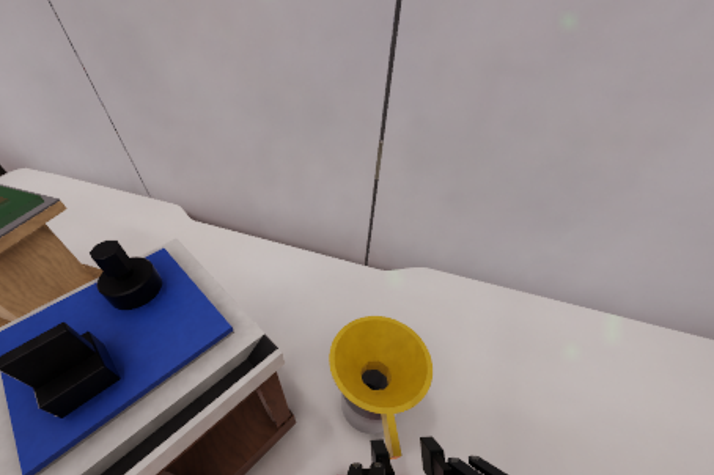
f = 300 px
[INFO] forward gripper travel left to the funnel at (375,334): 6 cm
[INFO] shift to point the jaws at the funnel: Left 0 cm, up 6 cm
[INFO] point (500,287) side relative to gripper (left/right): Right
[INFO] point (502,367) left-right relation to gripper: Right
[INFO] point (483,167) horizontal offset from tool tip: Right 11 cm
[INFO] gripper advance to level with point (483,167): 9 cm
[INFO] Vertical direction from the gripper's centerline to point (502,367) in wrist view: Up
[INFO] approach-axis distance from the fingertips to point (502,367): 13 cm
